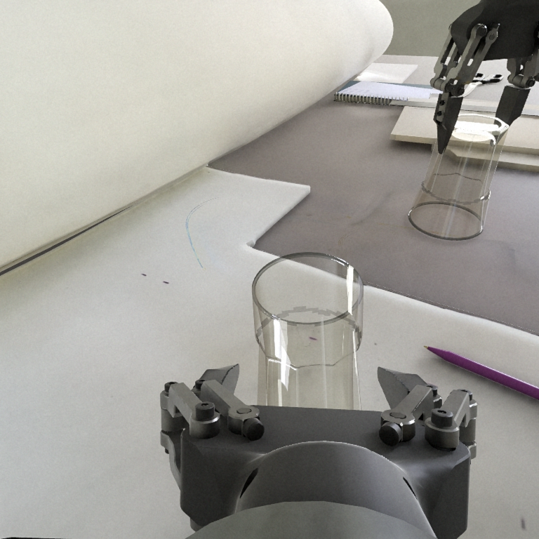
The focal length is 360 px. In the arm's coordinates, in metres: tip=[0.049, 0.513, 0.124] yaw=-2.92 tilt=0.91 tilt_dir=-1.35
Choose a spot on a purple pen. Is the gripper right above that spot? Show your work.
Purple pen: at (467, 361)
Going straight down, the gripper lands at: (305, 398)
Error right in the image: about 0.122 m
Error up in the image: about 0.032 m
Image right, in the arm's axes = (cos(yaw), sin(yaw)) = (cos(-2.92), sin(-2.92)) = (-0.976, -0.220)
Image up, in the arm's axes = (-sin(yaw), cos(yaw)) = (0.220, -0.976)
Move = error right * image right + error up * image up = 0.122 * (-0.976, -0.220) + 0.032 * (0.220, -0.976) = (-0.112, -0.058) m
Target = tip + move = (0.049, 0.513) + (-0.112, -0.058) = (-0.063, 0.455) m
Length of the move = sqrt((-0.112)^2 + (-0.058)^2) = 0.126 m
Lined up (within 0.02 m)? 0.126 >= 0.02, so no
